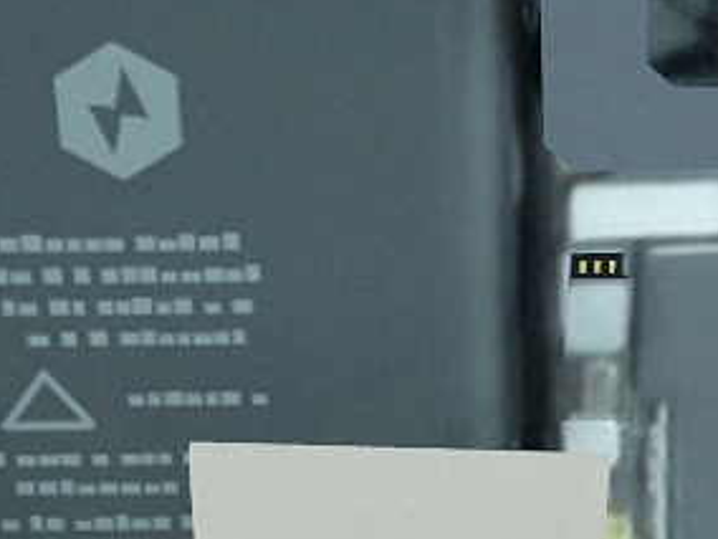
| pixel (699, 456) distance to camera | 0.127 m |
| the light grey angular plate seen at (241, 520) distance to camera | 0.102 m |
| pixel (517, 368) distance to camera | 0.125 m |
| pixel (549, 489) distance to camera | 0.100 m |
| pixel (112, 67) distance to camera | 0.116 m |
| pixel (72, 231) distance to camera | 0.121 m |
